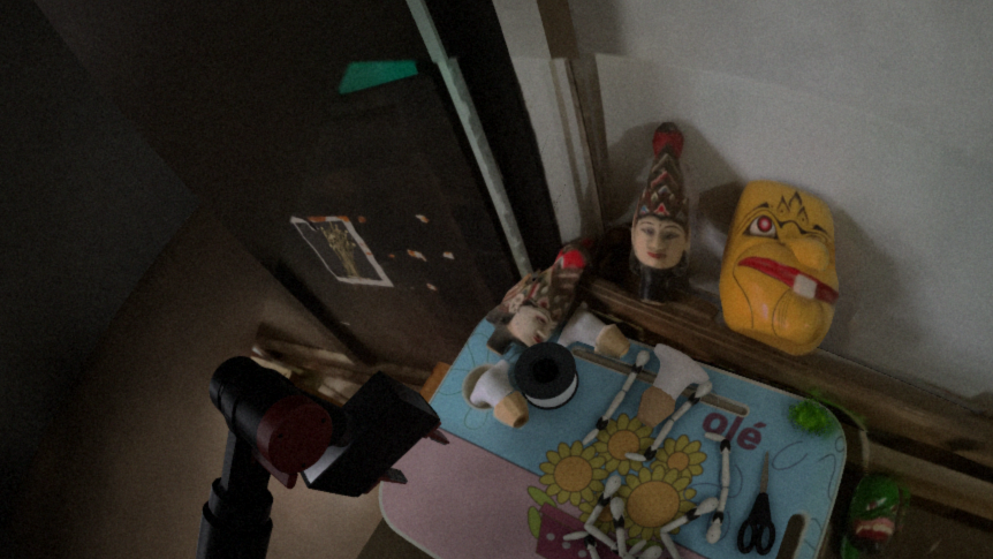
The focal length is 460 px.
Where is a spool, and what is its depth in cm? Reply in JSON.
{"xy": [544, 390], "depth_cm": 59.9}
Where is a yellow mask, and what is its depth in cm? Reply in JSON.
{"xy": [767, 263], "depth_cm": 46.1}
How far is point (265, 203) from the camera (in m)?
0.779
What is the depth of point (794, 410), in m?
0.483
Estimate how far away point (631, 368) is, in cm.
61.0
